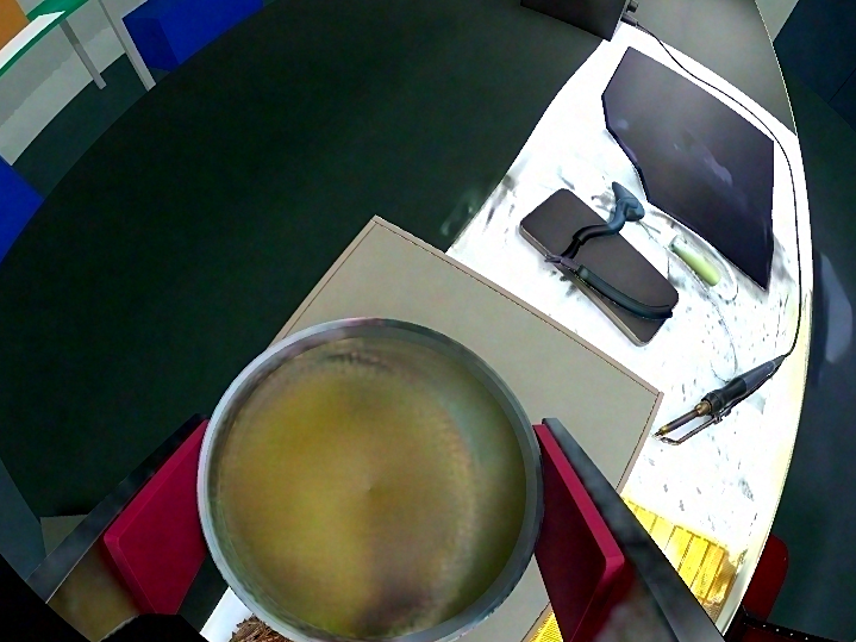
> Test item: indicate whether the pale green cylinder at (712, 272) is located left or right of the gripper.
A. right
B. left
A. right
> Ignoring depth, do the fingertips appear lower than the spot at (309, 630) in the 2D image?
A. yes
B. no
B. no
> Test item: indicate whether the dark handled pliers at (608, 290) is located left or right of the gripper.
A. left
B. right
B. right
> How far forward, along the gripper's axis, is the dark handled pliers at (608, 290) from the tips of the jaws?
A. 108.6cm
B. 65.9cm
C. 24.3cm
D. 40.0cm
C. 24.3cm
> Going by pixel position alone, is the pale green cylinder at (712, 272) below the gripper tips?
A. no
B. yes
A. no
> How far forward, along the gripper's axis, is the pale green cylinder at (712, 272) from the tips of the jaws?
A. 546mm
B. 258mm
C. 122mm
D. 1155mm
B. 258mm
